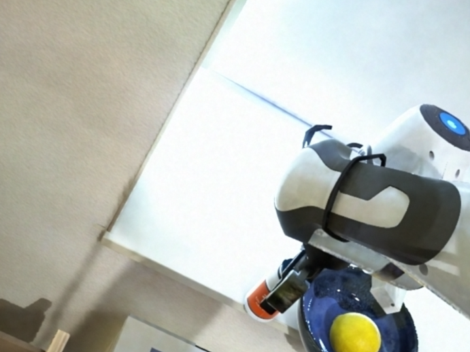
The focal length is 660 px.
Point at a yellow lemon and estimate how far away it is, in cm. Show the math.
Pixel: (362, 340)
Endpoints: (330, 338), (380, 338)
Apparent size = 380 − 330 = 50 px
True size ≈ 7.0 cm
Distance = focal length × true size ÷ apparent size = 660 × 7.0 ÷ 50 = 92.4 cm
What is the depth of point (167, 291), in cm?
96.5
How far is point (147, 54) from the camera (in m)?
0.677
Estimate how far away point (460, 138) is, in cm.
62.4
